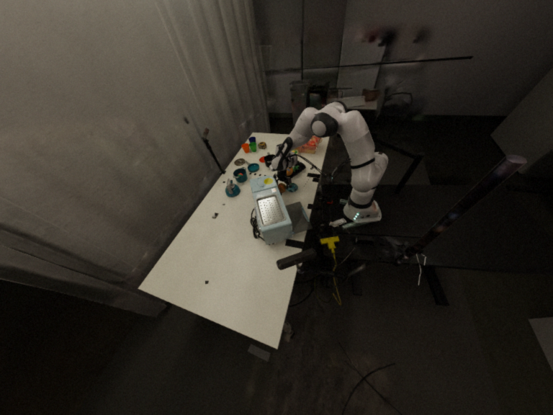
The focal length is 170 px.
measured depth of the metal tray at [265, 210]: 1.04 metres
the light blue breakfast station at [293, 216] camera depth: 1.17 metres
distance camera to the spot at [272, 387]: 1.24 metres
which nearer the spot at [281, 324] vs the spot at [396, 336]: the spot at [281, 324]
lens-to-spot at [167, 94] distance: 1.28 metres
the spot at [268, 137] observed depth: 1.93 metres
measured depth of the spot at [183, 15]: 1.30 metres
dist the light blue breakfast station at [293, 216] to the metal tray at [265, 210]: 0.23 metres
